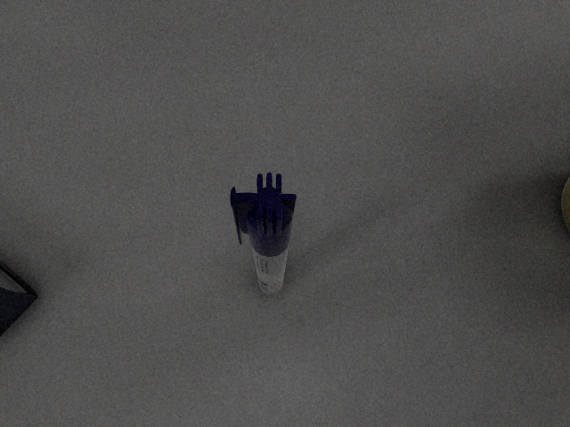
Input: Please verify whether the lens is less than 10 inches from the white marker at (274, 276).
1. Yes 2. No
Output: 1. Yes
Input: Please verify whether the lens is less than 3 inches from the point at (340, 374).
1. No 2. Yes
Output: 1. No
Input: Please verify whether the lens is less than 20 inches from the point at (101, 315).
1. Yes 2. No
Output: 1. Yes
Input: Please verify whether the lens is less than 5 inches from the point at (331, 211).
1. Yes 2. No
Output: 2. No
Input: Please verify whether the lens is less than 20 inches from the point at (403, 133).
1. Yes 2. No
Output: 1. Yes
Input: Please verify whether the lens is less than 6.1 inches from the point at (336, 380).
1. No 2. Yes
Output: 1. No
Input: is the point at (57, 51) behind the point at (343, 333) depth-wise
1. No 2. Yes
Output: 2. Yes
